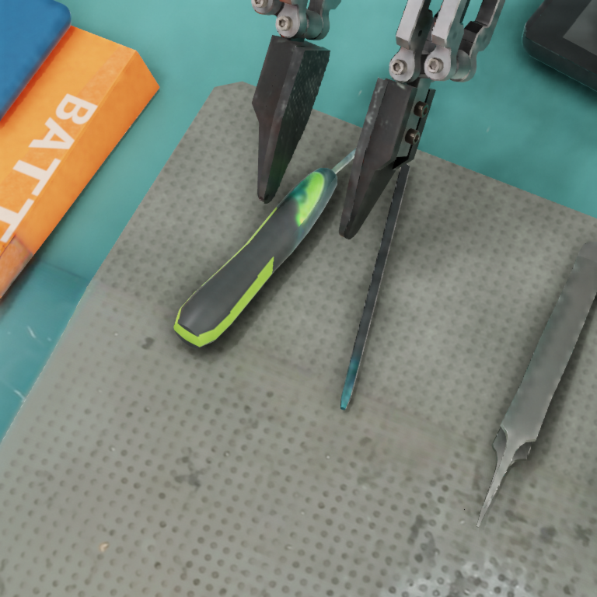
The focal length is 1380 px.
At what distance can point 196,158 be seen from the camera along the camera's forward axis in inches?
21.49

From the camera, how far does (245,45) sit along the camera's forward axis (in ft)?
1.901

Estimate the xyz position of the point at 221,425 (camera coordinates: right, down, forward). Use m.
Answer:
(-0.027, 0.045, 0.486)

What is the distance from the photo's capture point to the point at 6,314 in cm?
50.5

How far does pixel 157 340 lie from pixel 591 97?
214 millimetres

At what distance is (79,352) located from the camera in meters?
0.497

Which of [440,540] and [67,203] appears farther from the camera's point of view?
[67,203]

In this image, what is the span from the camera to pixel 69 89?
1.764ft

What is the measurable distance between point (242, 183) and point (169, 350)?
0.263 ft

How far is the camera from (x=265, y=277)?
50.7 cm

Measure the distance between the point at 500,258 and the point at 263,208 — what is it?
0.306 ft

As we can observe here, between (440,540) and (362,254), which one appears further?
(362,254)

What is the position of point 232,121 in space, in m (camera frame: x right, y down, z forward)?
(-0.027, -0.071, 0.556)

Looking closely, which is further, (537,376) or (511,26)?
(511,26)

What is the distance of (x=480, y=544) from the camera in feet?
1.541

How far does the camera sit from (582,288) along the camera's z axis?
0.521 metres

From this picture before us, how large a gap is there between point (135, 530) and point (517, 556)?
12.9 centimetres
